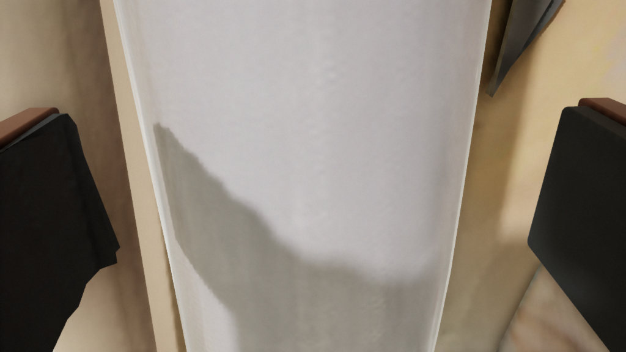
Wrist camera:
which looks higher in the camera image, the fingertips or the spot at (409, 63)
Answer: the spot at (409, 63)
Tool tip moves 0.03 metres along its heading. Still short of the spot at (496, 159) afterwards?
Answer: yes
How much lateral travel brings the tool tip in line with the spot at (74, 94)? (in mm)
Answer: 53 millimetres left
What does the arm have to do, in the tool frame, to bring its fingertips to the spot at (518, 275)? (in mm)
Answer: 88 millimetres right, 88 millimetres down and 80 millimetres forward
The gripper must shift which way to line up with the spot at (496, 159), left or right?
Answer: right
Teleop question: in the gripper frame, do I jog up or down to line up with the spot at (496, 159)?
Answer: down
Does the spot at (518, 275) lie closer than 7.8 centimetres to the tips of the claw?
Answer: no
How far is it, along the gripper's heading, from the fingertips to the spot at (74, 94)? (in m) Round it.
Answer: 0.03 metres
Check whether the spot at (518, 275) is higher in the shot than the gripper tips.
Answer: no
